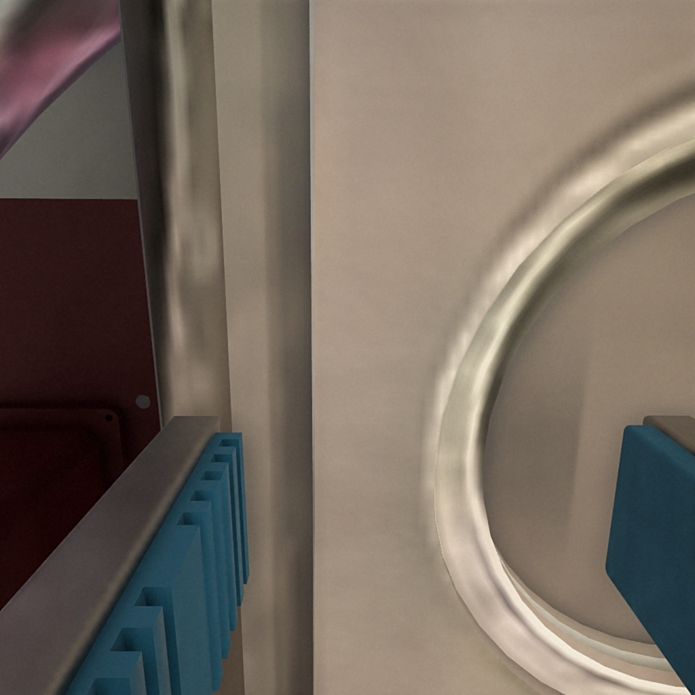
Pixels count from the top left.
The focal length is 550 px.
The surface at column 155, row 444 lies at a distance from the surface at column 1, row 599 of about 361 millimetres.
The z-distance from the camera to the surface at column 74, row 362 is 465 millimetres.
The surface at column 574, row 127 has a depth from the camera of 63 millimetres.
